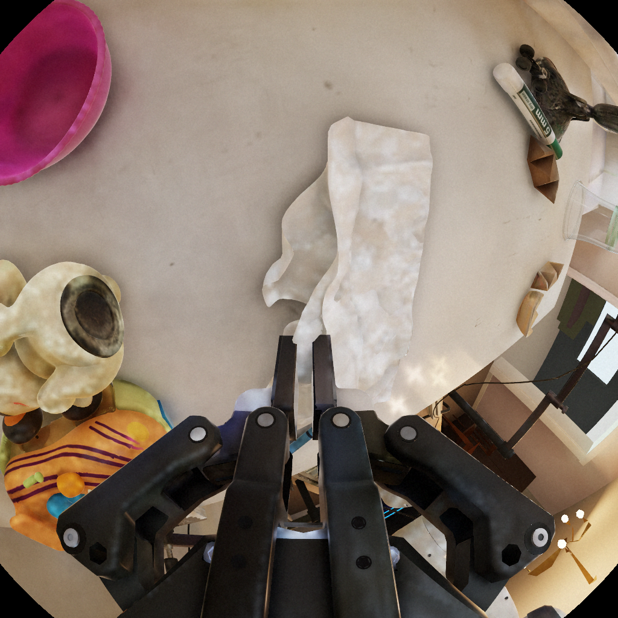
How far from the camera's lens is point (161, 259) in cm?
10.6

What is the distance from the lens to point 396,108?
0.356 ft

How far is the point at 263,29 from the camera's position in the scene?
6.9 centimetres

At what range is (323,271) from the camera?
0.120 metres

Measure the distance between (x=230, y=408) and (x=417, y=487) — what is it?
0.132 m

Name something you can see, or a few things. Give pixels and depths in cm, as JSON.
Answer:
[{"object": "brown angular strip", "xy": [543, 279], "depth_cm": 25.4}, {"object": "brown faceted block", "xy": [525, 309], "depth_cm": 27.6}, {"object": "marker pen", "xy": [521, 101], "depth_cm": 11.3}]

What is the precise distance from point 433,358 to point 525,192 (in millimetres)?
184

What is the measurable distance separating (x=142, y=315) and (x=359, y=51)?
162 millimetres

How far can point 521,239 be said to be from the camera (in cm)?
21.3

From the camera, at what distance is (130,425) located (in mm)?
104

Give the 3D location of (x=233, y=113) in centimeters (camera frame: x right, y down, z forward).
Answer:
(-3.0, -7.7, 8.7)

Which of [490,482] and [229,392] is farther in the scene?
[229,392]

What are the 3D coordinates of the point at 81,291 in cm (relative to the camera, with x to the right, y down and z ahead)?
(-7.1, -0.6, 6.5)

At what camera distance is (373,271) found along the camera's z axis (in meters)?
0.140

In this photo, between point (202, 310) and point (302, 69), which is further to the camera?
point (202, 310)

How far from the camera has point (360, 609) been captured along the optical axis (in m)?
0.027

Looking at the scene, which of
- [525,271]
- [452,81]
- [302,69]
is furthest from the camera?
[525,271]

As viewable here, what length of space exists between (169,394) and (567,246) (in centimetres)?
53.3
